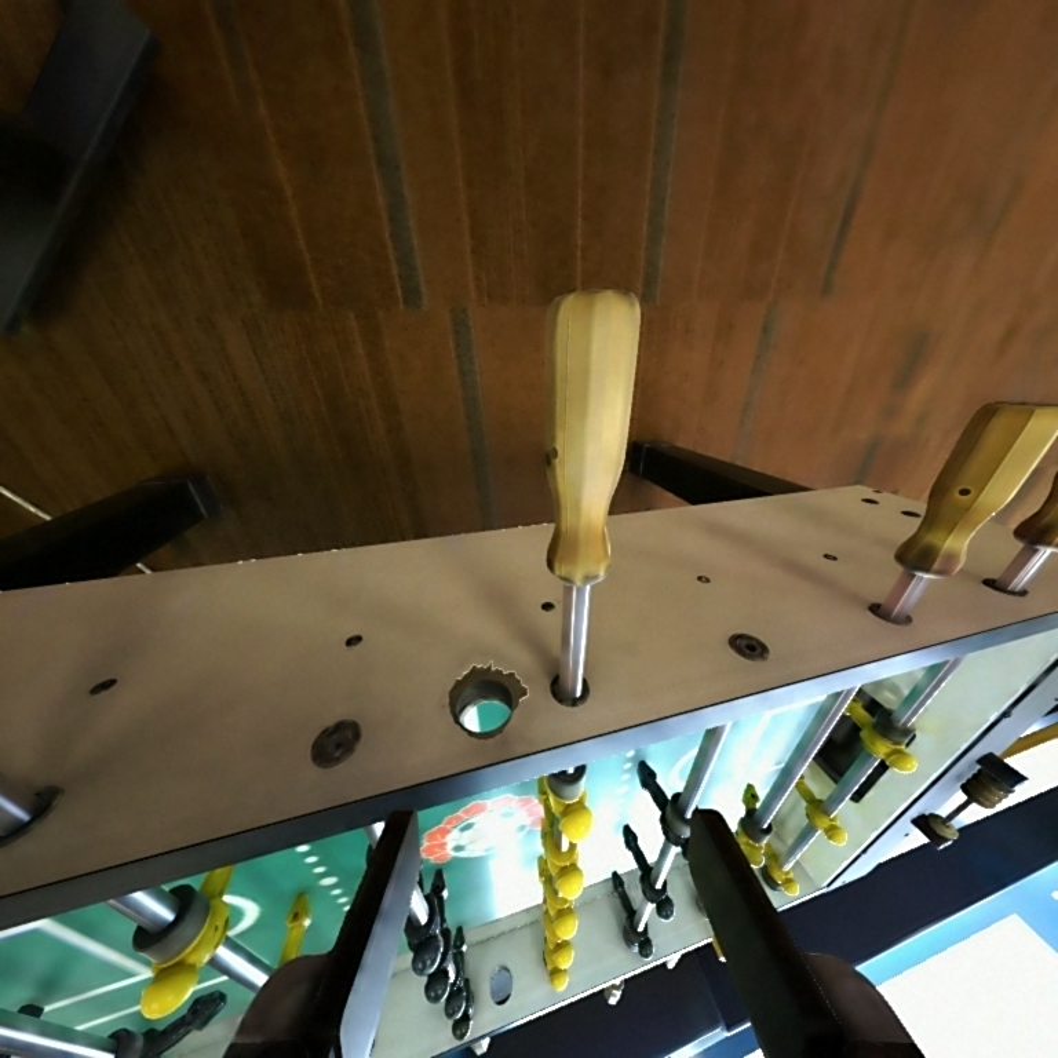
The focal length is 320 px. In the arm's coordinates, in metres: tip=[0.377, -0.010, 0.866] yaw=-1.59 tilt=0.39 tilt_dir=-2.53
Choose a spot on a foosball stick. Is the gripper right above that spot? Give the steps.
Foosball stick: at (188, 931)
Where the gripper would land: (454, 415)
Gap right in the image ≈ -0.237 m
Gap up in the image ≈ -0.241 m
Image right, in the arm's axes = (cos(yaw), sin(yaw)) = (cos(-1.59), sin(-1.59)) = (-0.019, -1.000)
Image up, in the arm's axes = (-sin(yaw), cos(yaw)) = (1.000, -0.019)
Move = gap right · image right + gap up · image up = -0.237 · (-0.019, -1.000) + (-0.241) · (1.000, -0.019) = (-0.236, 0.242) m
Target = tip + move = (0.377, -0.010) + (-0.236, 0.242) = (0.141, 0.232) m
Length of the move = √((-0.236)² + 0.242²) = 0.338 m
Lined up (within 0.02 m)? 0.338 ≥ 0.02, so no
